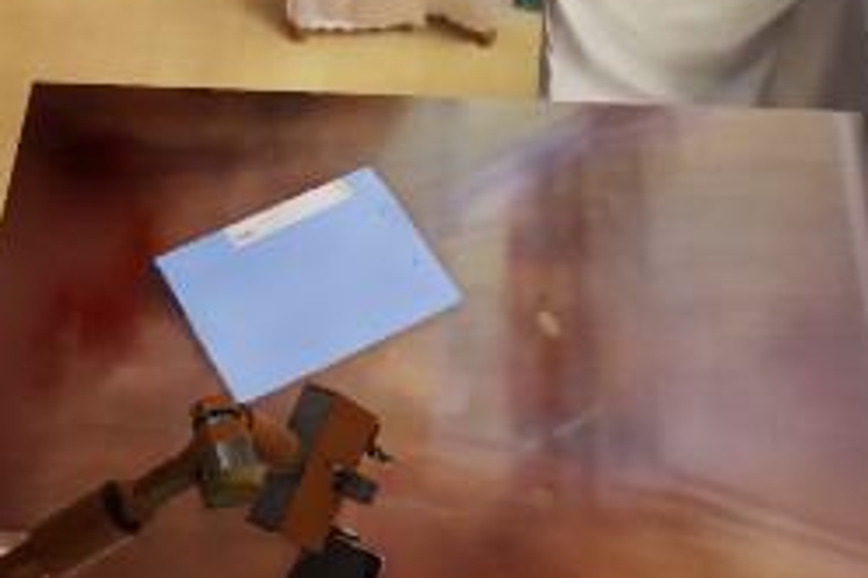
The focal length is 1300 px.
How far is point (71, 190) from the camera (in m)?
1.741
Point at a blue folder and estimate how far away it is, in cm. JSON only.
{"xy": [264, 289], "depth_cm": 163.6}
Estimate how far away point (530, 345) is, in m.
1.603
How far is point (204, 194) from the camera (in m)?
1.733
